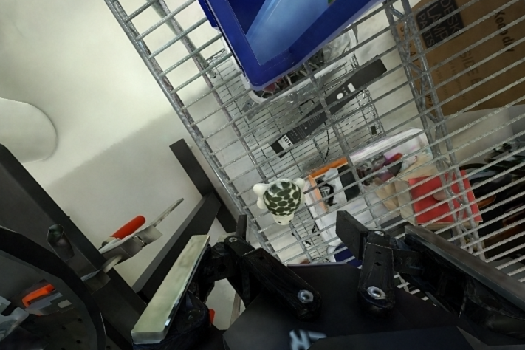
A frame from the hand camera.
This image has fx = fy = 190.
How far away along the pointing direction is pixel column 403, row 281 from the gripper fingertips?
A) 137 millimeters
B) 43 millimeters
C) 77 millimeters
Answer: C
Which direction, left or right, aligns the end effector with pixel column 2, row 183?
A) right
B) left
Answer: B
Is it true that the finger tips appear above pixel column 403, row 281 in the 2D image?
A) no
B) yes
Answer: B
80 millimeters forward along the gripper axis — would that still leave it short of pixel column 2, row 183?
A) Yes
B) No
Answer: B
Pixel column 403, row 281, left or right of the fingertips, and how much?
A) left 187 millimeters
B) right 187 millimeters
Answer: B
